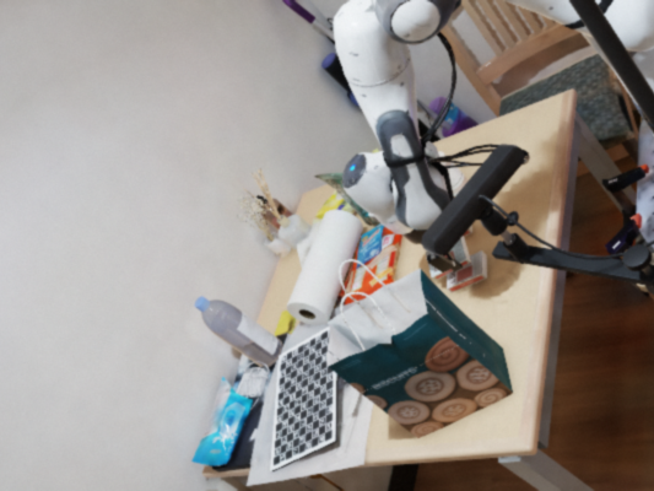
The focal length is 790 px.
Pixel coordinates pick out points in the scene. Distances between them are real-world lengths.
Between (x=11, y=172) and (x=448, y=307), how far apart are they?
3.332 feet

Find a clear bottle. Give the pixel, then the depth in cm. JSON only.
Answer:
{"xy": [237, 328], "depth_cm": 186.3}

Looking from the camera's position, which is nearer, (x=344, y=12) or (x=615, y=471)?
(x=344, y=12)

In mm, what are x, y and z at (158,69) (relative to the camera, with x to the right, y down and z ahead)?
(-448, -470, 2133)

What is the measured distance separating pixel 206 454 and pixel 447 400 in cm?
68.9

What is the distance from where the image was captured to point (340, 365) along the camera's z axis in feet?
4.481

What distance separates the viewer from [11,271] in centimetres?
170.8

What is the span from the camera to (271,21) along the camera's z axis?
251.5cm

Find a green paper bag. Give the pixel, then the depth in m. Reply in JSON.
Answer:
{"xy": [425, 371], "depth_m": 1.366}

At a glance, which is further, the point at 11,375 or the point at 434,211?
the point at 11,375

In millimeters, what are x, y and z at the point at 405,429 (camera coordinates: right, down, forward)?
(153, 358, 1544)

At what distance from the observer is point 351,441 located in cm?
162.4

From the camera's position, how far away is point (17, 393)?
5.432 ft

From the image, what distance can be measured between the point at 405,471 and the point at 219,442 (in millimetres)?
835

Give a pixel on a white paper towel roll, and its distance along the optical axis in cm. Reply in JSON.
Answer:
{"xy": [339, 246], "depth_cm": 195.0}

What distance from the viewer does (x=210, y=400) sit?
78.78 inches

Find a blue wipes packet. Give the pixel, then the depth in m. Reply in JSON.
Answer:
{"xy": [239, 406], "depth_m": 1.884}

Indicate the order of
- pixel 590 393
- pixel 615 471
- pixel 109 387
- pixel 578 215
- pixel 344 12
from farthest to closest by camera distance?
1. pixel 578 215
2. pixel 590 393
3. pixel 615 471
4. pixel 109 387
5. pixel 344 12

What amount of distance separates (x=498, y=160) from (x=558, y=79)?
1534mm

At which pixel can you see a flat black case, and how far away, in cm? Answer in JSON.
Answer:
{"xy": [238, 457], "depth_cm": 181.8}

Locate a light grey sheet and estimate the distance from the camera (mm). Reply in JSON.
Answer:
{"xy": [335, 456], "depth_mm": 1630}

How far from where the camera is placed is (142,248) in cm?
196.2

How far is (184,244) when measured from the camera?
6.751ft
